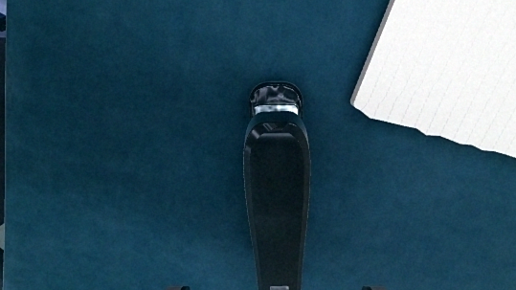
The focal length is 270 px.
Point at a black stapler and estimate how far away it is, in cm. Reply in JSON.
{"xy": [270, 147], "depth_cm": 10.5}
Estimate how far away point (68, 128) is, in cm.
16.6
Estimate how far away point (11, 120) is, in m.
0.164
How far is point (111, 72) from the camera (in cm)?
15.5
